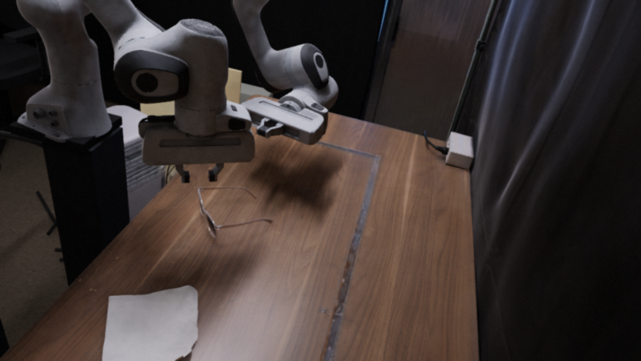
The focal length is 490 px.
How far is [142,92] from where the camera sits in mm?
752

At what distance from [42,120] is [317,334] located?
2.913 feet

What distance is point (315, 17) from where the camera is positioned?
262.6 centimetres

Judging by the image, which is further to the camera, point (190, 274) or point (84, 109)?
point (84, 109)

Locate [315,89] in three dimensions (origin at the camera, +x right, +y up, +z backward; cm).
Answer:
(-1.3, 21.8, -116.3)

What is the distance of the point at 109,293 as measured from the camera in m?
0.865

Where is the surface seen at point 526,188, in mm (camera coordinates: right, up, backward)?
(376, -15, -887)

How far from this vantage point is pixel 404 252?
42.68 inches

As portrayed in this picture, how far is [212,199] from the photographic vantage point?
1.134m

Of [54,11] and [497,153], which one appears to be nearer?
[54,11]

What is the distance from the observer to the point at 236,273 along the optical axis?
95.3cm

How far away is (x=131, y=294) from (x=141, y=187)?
3.753 ft

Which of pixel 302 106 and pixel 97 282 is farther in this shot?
pixel 302 106

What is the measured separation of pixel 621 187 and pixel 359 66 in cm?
220.6

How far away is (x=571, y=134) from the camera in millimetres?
762

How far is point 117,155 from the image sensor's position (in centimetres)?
135.2

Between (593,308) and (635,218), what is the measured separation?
4.70 inches

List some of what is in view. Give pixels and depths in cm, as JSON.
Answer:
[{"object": "white paper", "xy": [152, 339], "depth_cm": 80.2}, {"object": "white box", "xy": [463, 156], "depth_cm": 141.7}, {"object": "glasses", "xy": [214, 227], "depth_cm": 99.5}]
